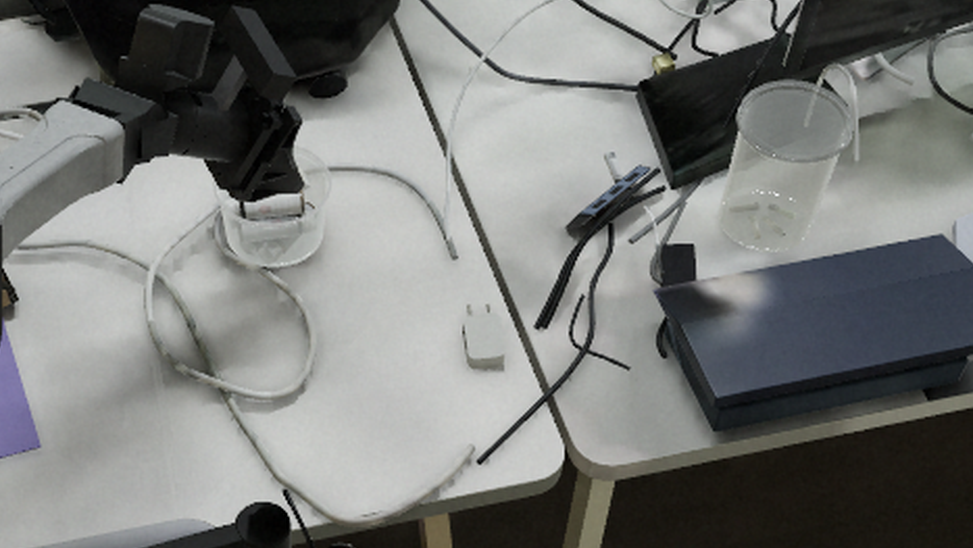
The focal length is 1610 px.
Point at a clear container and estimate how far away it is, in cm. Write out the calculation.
Pixel: (790, 203)
Opposite edges: (725, 184), (818, 208)
Size in the image = sqrt((818 - 725)^2 + (208 - 184)^2) = 96 px
Actual size: about 9.2 cm
Depth = focal length * actual size / size in the image = 1610 * 9.2 / 96 = 154.3 cm
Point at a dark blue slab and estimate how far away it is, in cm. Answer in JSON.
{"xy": [903, 282], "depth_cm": 153.0}
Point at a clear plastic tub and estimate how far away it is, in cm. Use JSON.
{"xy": [238, 230], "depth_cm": 158.6}
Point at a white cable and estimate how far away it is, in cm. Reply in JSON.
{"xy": [240, 421], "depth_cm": 149.2}
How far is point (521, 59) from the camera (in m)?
1.81
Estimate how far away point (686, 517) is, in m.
2.29
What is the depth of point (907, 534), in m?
2.27
